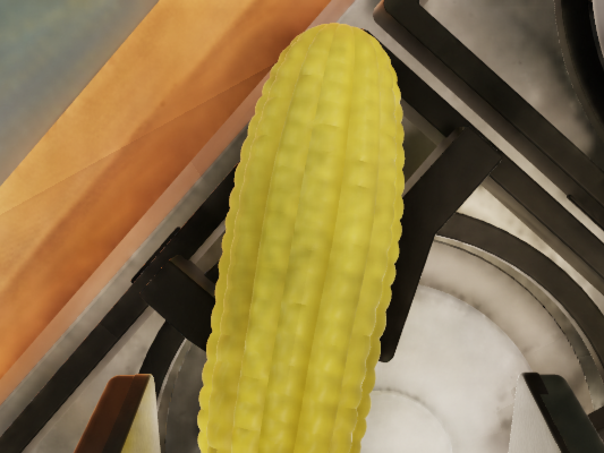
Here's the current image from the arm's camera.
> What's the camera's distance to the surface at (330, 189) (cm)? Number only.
12.3
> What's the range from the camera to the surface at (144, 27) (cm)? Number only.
18.0
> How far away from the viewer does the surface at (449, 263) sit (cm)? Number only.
16.6
